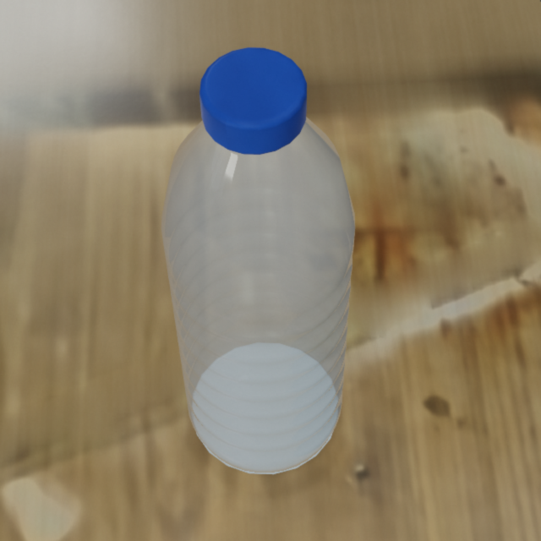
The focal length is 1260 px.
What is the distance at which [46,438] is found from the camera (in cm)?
50.9

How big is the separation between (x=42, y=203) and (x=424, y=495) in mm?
219

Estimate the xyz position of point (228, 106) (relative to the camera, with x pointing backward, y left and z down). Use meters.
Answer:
(-0.342, 0.011, -0.045)

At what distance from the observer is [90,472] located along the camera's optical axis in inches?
19.71

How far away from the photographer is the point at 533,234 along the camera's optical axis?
0.56 meters

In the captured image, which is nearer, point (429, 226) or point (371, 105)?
point (429, 226)

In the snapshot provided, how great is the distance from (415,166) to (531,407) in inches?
5.17

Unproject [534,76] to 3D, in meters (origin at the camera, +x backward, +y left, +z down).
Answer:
(-0.612, -0.129, -0.095)

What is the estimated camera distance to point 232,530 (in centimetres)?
48.7

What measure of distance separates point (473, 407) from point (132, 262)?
16.1 cm

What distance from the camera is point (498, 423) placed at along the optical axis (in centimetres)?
51.0

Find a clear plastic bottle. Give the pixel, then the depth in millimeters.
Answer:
(241, 385), 433 millimeters

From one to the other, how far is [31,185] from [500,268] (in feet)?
0.71

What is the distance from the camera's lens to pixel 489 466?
1.640 feet

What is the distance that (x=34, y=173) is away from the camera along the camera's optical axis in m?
0.58

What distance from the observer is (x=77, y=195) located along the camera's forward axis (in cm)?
57.6

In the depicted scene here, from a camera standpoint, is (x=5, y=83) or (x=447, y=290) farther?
(x=5, y=83)

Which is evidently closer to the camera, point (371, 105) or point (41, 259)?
point (41, 259)
